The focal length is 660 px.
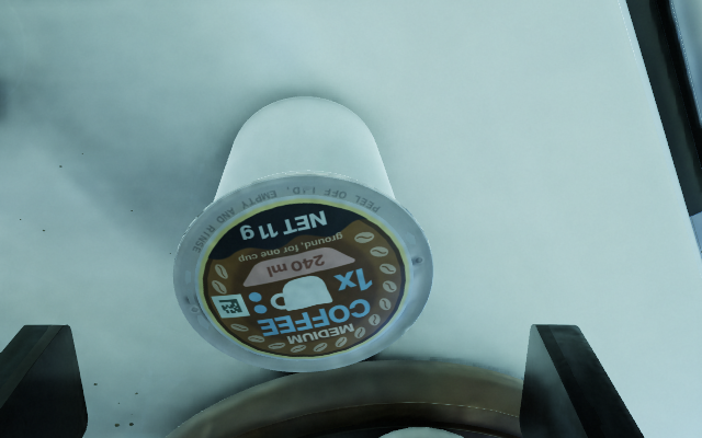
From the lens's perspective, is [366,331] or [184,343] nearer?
[366,331]

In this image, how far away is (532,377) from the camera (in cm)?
10.7

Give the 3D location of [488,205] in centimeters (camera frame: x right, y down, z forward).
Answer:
(3.7, -0.4, 17.9)

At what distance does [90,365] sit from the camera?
206 mm

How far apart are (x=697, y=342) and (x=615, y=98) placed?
0.337 feet

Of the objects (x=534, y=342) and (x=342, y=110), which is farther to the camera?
(x=342, y=110)

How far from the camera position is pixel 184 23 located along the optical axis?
0.472 feet

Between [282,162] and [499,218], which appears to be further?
[499,218]

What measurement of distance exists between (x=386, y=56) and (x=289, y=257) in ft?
0.185

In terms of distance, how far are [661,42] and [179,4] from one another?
0.160 meters

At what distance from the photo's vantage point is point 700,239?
1340mm

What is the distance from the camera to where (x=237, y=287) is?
12.6cm

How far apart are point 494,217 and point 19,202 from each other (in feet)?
0.407

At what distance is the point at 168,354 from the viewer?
20.5cm

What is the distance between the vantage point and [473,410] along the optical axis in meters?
0.201

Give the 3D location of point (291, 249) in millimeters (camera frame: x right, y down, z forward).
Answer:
(-11, 6, 122)

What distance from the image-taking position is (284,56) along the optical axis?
0.150m
